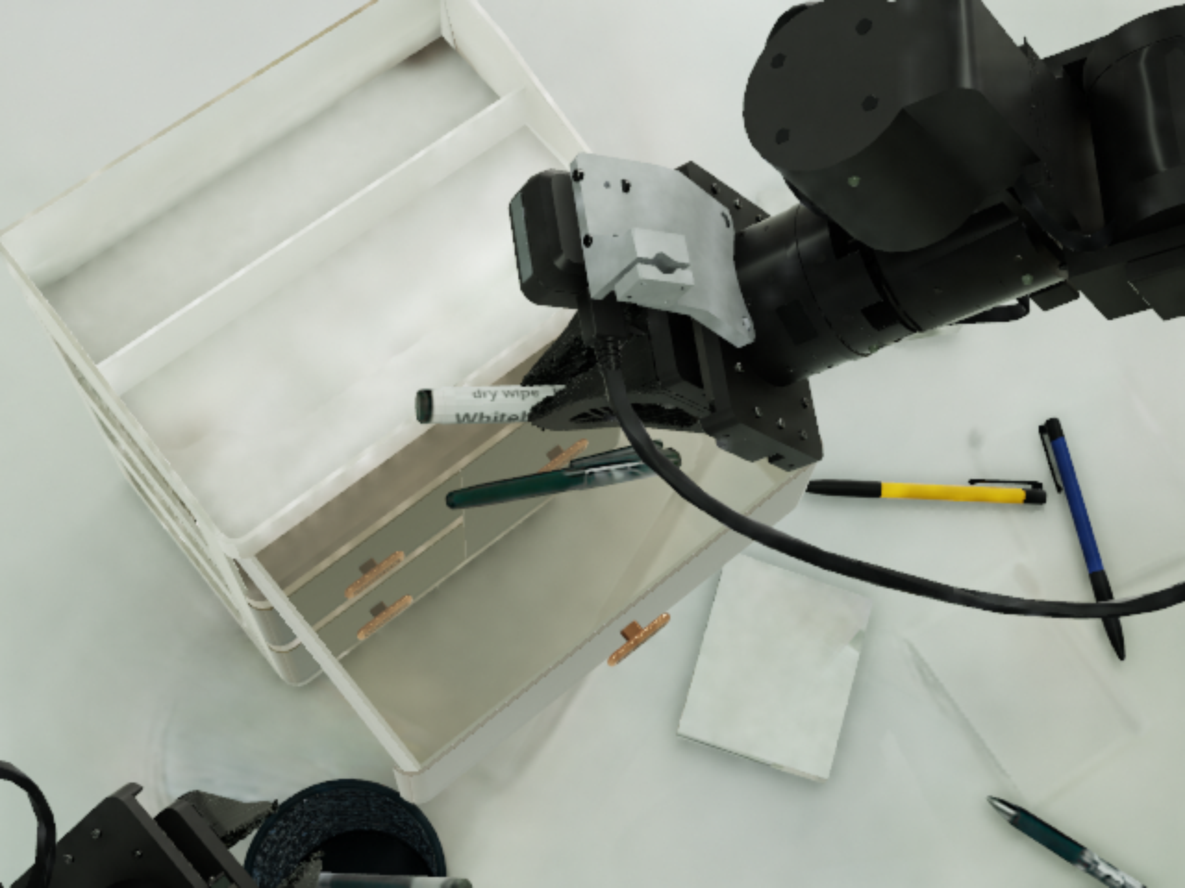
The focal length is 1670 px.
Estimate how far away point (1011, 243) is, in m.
0.523
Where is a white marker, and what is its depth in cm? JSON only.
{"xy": [471, 407], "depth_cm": 62.9}
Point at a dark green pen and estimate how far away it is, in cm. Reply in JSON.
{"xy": [598, 465], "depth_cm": 73.2}
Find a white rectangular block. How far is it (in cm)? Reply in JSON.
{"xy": [785, 622], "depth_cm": 86.0}
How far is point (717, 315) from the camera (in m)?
0.544
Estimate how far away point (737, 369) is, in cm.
56.3
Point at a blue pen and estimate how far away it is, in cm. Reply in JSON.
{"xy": [1078, 517], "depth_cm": 89.4}
